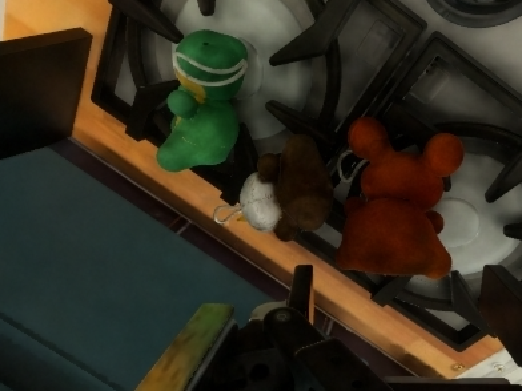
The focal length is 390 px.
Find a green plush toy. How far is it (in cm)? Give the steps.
Location: (204, 52)
Endpoints: (193, 166), (216, 31)
Size in the image = √((216 − 193)² + (166 − 31)²) = 137 px
Real size ≈ 6.2 cm
Distance = focal length × real size / size in the image = 390 × 6.2 / 137 = 17.6 cm
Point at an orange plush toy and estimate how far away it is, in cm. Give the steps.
Location: (394, 201)
Endpoints: (387, 275), (401, 151)
Size in the image = √((401 − 387)² + (275 − 151)²) = 125 px
Real size ≈ 5.7 cm
Distance = focal length × real size / size in the image = 390 × 5.7 / 125 = 17.8 cm
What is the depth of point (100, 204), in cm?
22.0
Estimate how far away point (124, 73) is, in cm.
23.2
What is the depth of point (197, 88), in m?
0.177
